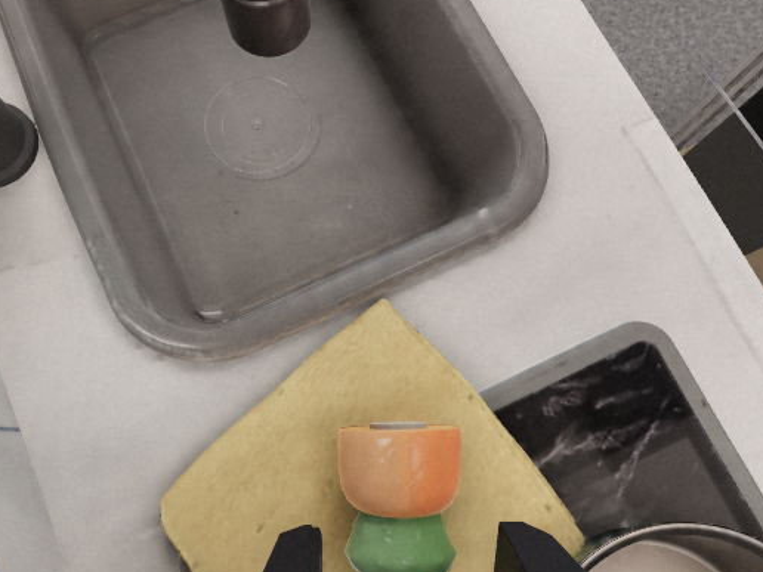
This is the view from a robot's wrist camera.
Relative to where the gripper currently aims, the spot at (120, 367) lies 10.3cm to the left and 2.7cm up.
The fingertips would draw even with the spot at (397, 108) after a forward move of 20.1cm.
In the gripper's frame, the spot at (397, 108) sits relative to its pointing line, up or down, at 12.6cm up.
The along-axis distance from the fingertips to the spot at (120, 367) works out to 7.1cm.
